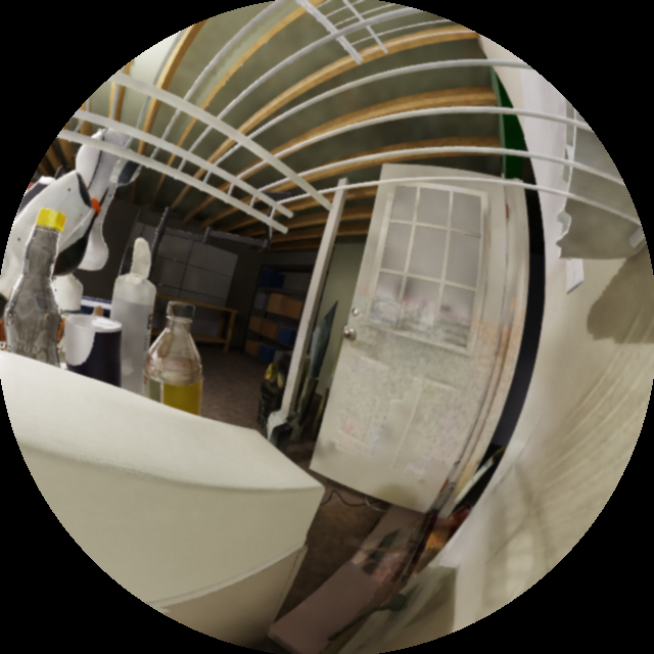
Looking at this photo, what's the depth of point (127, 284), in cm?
about 25.6cm
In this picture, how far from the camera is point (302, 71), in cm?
about 73.5cm
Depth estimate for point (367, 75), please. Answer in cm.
about 71.3cm
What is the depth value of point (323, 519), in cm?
about 99.4cm
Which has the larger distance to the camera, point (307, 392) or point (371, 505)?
point (307, 392)
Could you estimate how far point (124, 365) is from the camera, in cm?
about 26.6cm
